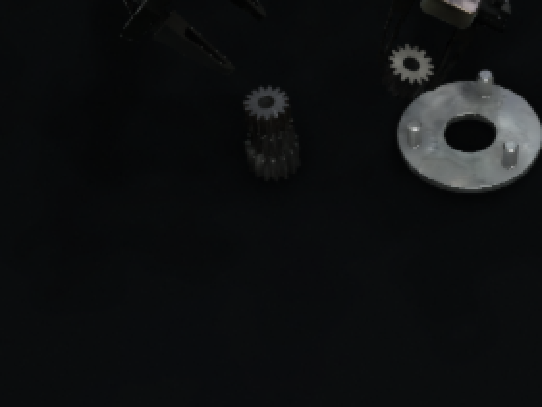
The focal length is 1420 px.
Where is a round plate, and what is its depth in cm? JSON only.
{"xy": [475, 172], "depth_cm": 132.1}
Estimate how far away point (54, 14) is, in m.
1.49
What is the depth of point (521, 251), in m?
1.27
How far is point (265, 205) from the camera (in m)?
1.32
